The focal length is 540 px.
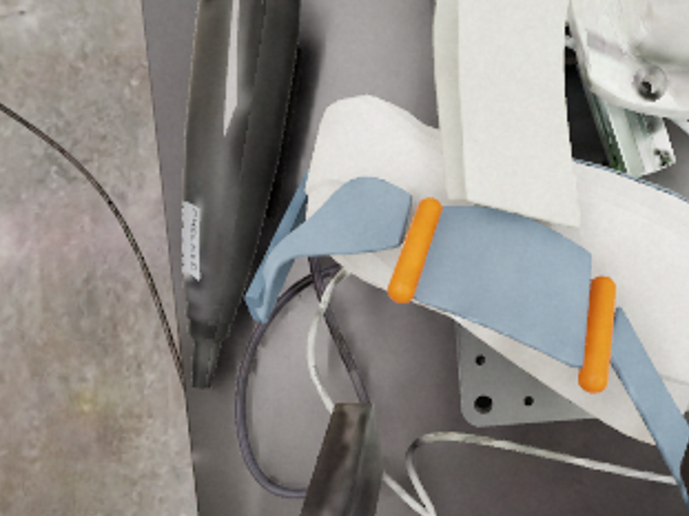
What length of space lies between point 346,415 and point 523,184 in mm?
113

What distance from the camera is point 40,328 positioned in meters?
1.221

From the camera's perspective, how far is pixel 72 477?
1.204 metres

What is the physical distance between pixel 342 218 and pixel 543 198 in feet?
0.242

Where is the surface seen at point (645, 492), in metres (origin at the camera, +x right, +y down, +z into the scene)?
(0.180, 0.139, 0.271)

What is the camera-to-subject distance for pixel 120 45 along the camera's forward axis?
3.901 ft

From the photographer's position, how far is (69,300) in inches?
47.55

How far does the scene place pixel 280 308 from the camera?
1.052ft

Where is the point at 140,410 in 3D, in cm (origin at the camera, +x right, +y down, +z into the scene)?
(-36.4, 31.2, 117.2)

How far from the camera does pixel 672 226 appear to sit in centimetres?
17.2

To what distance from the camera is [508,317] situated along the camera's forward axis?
16.1 cm

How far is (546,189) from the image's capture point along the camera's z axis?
176 millimetres

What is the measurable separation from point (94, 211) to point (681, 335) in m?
1.174

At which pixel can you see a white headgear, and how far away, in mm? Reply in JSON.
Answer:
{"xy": [594, 253], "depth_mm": 178}

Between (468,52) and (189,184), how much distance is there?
0.168m
